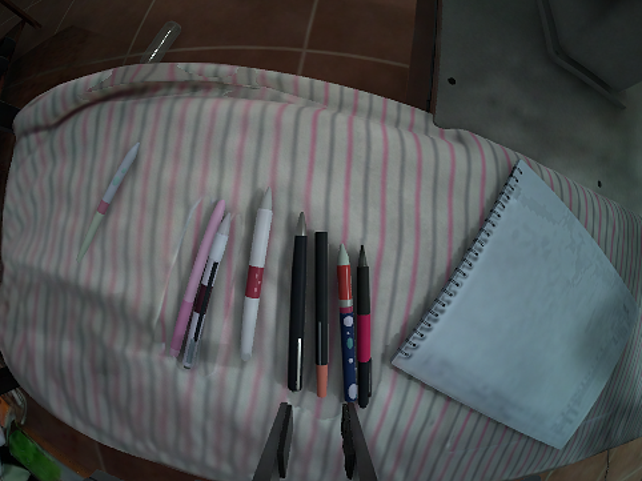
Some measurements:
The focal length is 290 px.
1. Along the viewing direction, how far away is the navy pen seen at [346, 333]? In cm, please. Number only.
21.3
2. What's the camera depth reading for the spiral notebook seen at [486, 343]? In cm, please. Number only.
21.6
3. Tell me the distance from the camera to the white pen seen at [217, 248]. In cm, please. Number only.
21.3
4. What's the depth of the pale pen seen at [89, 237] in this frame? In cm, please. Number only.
21.6
